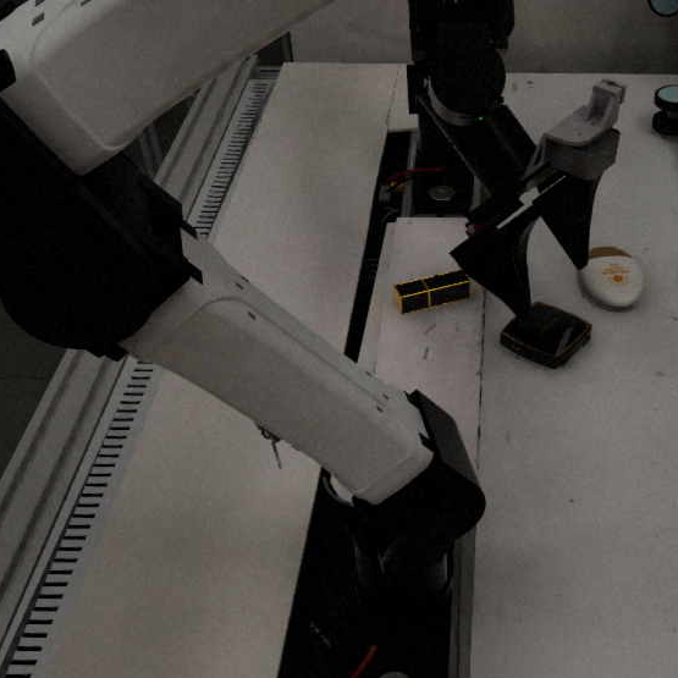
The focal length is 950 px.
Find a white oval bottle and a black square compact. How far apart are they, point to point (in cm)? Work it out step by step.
White oval bottle: at (622, 275), depth: about 95.6 cm
Black square compact: at (546, 337), depth: about 89.1 cm
Difference in the image plane: about 10.4 cm
Depth difference = 95.6 - 89.1 = 6.5 cm
Total distance = sqrt(difference in the image plane^2 + depth difference^2) = sqrt(10.4^2 + 6.5^2) = 12.3 cm
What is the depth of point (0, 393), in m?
1.983
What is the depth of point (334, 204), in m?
1.097
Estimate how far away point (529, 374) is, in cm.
88.2
